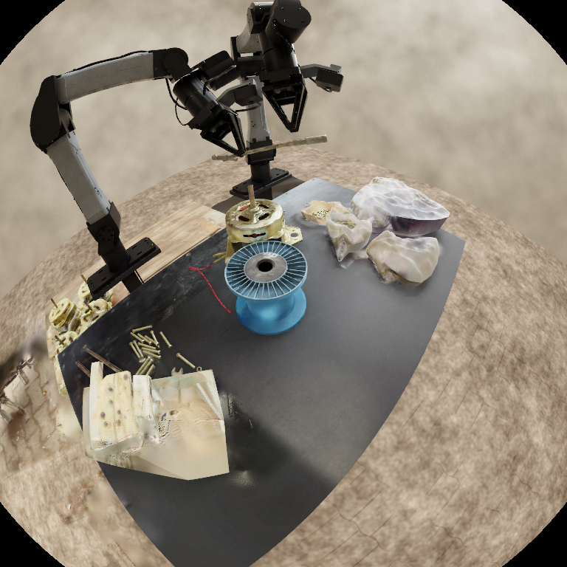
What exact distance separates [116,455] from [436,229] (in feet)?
2.431

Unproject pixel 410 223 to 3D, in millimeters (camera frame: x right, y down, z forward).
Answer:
(286, -135, 492)

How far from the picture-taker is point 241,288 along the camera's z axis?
0.343 meters

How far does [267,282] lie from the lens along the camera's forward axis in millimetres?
344

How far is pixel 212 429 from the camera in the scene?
281 mm

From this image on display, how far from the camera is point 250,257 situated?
0.391m

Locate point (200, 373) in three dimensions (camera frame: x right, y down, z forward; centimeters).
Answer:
(-12.0, 13.1, 32.8)

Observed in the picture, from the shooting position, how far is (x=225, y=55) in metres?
0.313

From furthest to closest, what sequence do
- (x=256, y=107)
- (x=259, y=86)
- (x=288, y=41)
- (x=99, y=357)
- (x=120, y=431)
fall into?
1. (x=259, y=86)
2. (x=256, y=107)
3. (x=99, y=357)
4. (x=288, y=41)
5. (x=120, y=431)

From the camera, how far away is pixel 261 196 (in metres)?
0.774

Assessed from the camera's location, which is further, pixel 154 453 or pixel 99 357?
pixel 99 357

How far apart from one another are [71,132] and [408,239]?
2.360ft

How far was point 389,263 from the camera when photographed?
0.443 metres

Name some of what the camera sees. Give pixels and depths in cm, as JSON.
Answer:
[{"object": "cream container", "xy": [183, 416], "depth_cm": 26.7}, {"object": "blue spool", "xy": [261, 269], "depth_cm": 38.1}, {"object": "beige bag", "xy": [396, 252], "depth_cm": 44.6}]

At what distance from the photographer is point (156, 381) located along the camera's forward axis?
0.970 ft

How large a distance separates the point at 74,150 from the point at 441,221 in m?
0.798

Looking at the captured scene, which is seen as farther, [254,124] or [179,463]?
[254,124]

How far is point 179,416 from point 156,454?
0.203 feet
